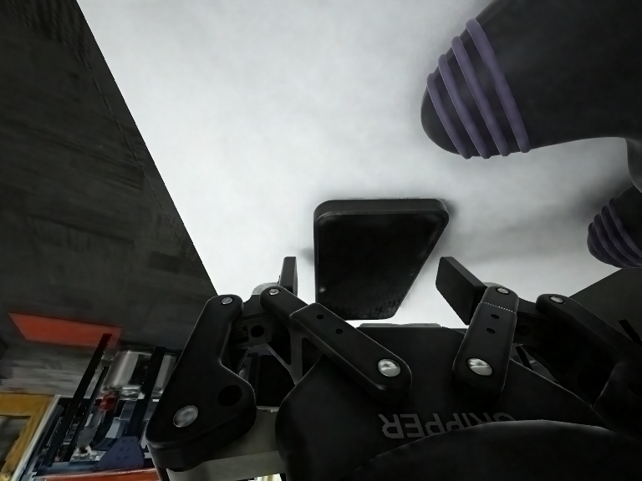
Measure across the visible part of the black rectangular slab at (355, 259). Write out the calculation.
Actual size ≈ 6.7 cm
Opposite edges: (314, 260), (427, 258)
Apparent size = √((427 - 314)² + (260 - 258)²) = 113 px
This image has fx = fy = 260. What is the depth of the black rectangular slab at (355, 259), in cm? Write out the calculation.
Distance = focal length · actual size / apparent size = 260 · 6.7 / 113 = 15.4 cm
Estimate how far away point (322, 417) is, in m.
0.063
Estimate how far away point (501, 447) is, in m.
0.034
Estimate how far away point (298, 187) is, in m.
0.122
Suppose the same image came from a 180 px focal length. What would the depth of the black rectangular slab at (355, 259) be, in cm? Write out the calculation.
Distance = focal length · actual size / apparent size = 180 · 6.7 / 113 = 10.7 cm
